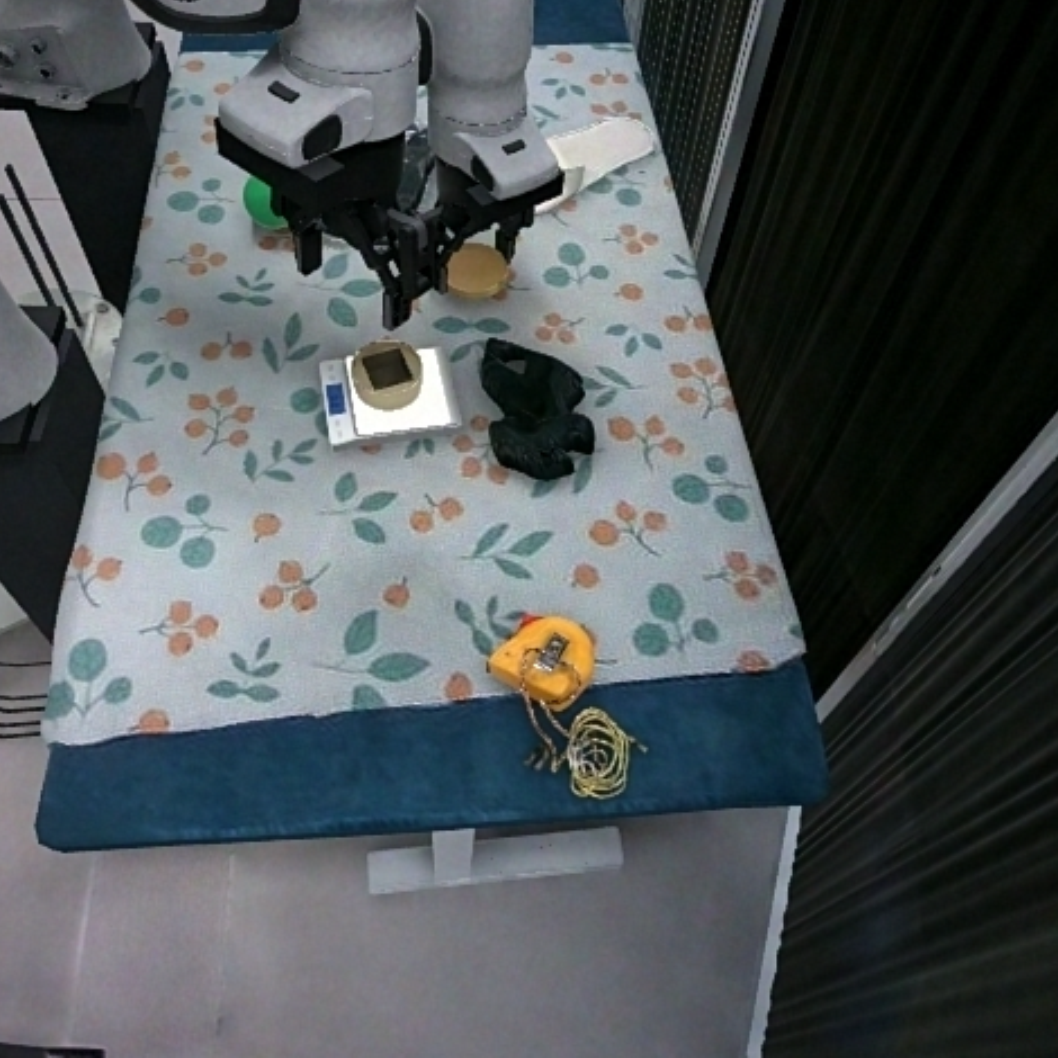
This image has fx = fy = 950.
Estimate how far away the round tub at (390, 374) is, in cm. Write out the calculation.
Actual span: about 6.7 cm
Opposite edges: (351, 375), (423, 375)
Apparent span = 423 - 351 = 72 px
Depth = focal length * actual span / apparent span = 950 * 6.7 / 72 = 88.4 cm
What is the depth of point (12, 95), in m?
1.11
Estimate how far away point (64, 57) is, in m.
1.09
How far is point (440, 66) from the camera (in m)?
0.77
